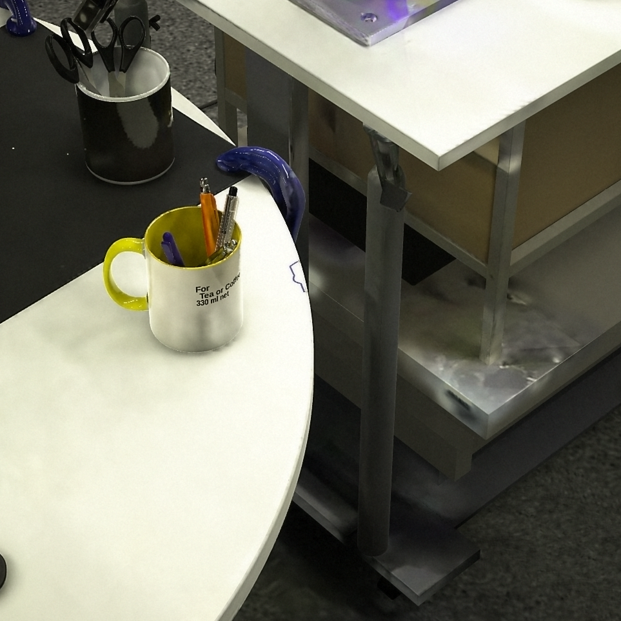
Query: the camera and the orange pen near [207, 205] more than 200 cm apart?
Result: no
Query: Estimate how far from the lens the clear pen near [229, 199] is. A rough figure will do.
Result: 142 cm
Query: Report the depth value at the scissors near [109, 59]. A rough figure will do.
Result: 160 cm
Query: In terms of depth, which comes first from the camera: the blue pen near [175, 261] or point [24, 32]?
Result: the blue pen near [175, 261]
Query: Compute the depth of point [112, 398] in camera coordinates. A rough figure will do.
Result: 142 cm
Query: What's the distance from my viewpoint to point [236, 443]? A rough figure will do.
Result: 138 cm
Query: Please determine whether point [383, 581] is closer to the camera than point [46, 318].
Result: no
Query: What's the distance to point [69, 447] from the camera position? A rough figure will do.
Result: 137 cm
